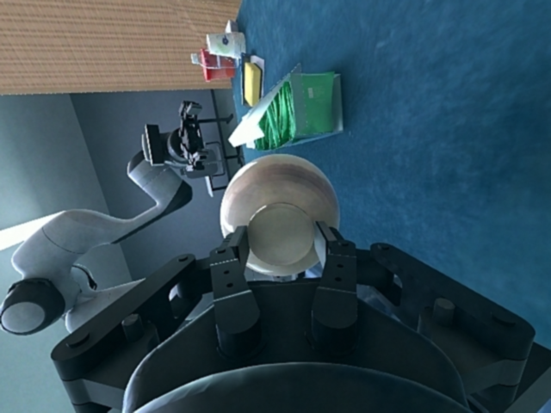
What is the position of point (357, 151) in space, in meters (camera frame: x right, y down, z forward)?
(0.139, -0.093, 0.354)

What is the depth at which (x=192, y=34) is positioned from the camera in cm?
97.1

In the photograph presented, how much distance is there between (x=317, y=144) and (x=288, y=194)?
34.1cm

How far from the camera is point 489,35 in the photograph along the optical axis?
0.184m

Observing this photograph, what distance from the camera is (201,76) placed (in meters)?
1.078

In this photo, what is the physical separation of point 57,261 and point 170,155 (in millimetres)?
368

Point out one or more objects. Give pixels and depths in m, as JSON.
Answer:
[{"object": "white bowl", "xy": [287, 194], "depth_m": 0.152}, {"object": "clear box", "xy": [314, 89], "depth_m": 0.339}, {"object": "yellow sponge", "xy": [250, 88], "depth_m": 0.655}]

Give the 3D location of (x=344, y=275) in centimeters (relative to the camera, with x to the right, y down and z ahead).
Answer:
(2.5, 2.5, 7.6)

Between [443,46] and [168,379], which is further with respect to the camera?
[443,46]

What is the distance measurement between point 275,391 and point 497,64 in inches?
11.43

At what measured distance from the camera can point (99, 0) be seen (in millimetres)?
810

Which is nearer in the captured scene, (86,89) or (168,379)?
(168,379)

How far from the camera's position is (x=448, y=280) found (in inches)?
3.04

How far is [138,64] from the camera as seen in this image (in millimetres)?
958

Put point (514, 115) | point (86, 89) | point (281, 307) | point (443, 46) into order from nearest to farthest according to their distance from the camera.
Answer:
point (281, 307) → point (514, 115) → point (443, 46) → point (86, 89)

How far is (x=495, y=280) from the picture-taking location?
0.218m

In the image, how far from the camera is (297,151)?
21.48 inches

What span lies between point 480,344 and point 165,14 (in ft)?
4.323
